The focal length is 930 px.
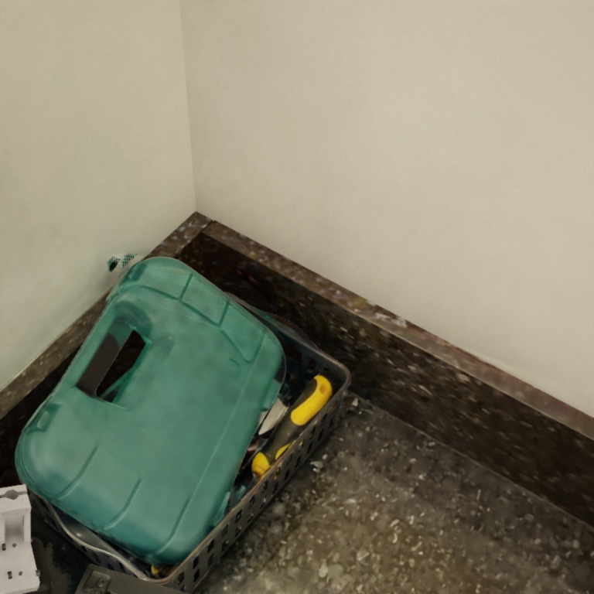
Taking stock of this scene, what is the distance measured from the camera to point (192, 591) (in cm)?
77.8

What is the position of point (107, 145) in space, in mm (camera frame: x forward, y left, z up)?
(741, 151, 120)

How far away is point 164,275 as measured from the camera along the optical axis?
808 millimetres

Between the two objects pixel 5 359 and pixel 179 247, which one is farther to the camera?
pixel 179 247

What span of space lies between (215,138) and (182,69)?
0.07 metres

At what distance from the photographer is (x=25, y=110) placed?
0.64 meters

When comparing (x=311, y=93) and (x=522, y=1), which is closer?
(x=522, y=1)

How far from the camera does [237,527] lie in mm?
812

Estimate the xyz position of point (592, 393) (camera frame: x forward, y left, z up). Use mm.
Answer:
(746, -237, -77)

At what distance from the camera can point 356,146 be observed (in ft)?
2.37

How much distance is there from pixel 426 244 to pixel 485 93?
16.0 cm

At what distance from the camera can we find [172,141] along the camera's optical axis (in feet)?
2.69

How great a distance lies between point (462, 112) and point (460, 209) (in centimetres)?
8.6

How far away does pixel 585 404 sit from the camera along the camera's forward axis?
2.490 ft

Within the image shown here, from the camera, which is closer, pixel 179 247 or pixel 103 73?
pixel 103 73

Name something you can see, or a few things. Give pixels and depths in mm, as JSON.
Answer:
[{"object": "teal tool case", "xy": [198, 426], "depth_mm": 769}, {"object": "dark grey plastic basket", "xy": [296, 336], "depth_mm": 857}]

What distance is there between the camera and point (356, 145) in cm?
72.2

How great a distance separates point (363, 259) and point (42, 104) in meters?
0.30
